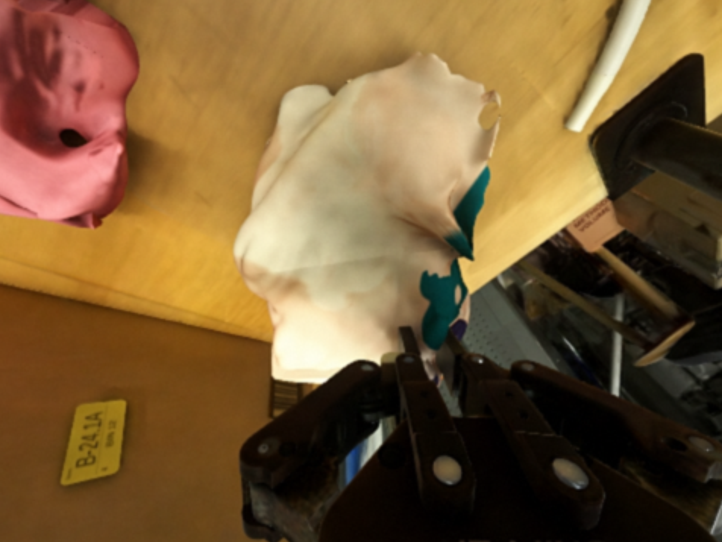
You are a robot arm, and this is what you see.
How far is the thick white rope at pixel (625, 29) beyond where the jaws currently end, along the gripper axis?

About 43 millimetres

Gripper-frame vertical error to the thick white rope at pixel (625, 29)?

183 millimetres up

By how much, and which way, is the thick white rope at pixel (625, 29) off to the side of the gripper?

120 millimetres to the right

